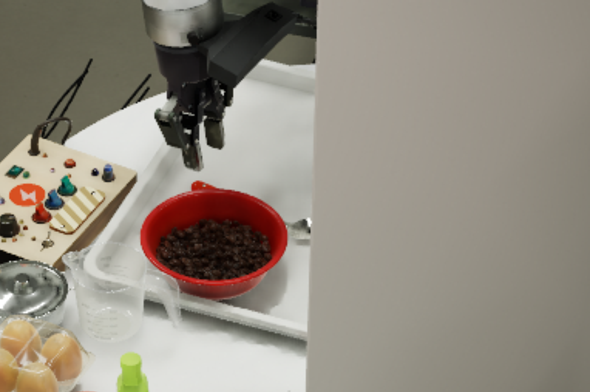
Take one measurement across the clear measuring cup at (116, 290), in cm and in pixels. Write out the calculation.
Actual span ≈ 10.5 cm
Endpoints: (76, 300), (171, 277)
Apparent span = sqrt((171 - 76)^2 + (300 - 277)^2) = 98 px
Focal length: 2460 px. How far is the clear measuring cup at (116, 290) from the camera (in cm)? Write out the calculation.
Depth = focal length * actual span / apparent span = 2460 * 10.5 / 98 = 263.6 cm
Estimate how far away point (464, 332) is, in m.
1.26
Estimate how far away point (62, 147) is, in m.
2.89
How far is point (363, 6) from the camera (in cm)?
115.8
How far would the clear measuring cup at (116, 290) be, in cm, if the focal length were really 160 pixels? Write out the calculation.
Depth = focal length * actual span / apparent span = 160 * 10.5 / 98 = 17.1 cm
